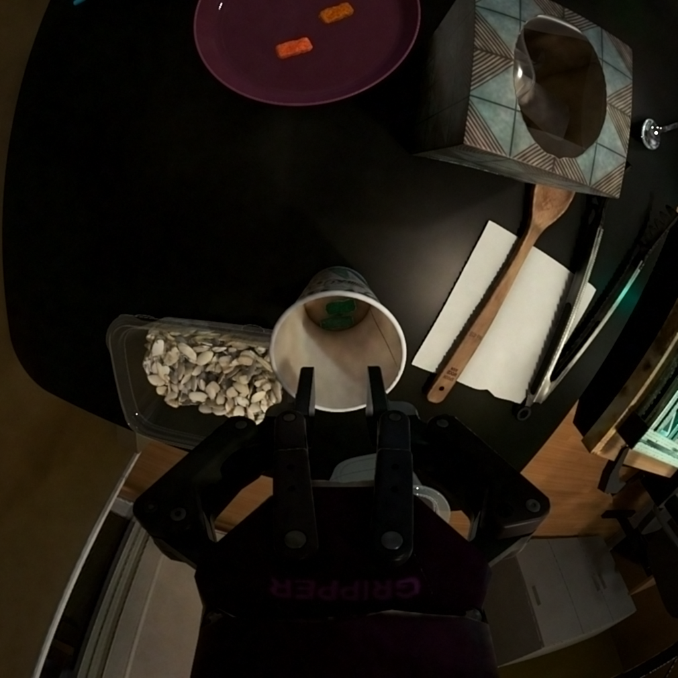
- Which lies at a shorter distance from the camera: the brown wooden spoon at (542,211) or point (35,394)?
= brown wooden spoon at (542,211)
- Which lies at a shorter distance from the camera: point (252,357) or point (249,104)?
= point (249,104)
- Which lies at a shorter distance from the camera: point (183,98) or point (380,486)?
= point (380,486)
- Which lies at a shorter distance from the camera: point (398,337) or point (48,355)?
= point (398,337)
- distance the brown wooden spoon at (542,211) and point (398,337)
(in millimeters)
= 199
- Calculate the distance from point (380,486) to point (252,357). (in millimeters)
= 237
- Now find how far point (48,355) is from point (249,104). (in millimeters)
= 412
